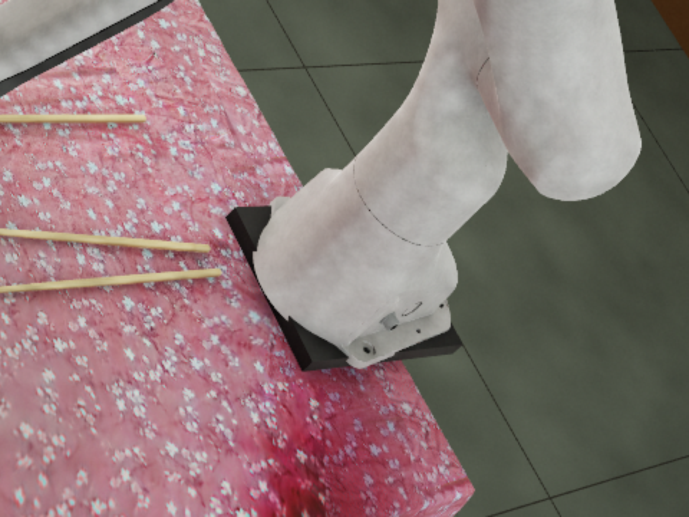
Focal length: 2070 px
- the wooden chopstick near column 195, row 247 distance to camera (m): 1.87
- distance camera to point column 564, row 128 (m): 1.64
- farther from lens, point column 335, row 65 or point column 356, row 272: point column 335, row 65
